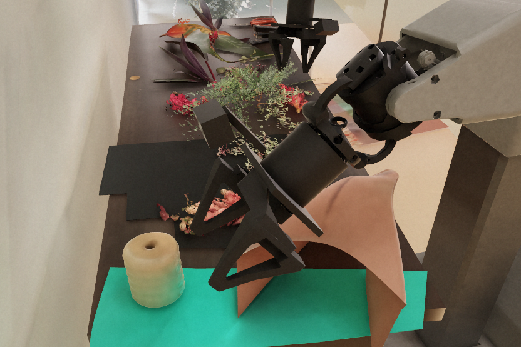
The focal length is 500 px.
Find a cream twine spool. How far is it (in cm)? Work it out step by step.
Pixel: (158, 276)
Opposite edges: (147, 233), (161, 306)
Apparent span = sqrt((161 - 147)^2 + (306 - 233)^2) = 74 px
Real span ≈ 10.0 cm
Depth = focal length * real span / apparent span = 500 * 10.0 / 74 = 67.6 cm
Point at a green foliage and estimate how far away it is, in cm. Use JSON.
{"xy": [259, 86], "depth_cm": 98.4}
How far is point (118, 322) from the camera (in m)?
0.660
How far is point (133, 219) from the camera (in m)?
0.831
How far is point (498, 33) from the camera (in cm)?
37.9
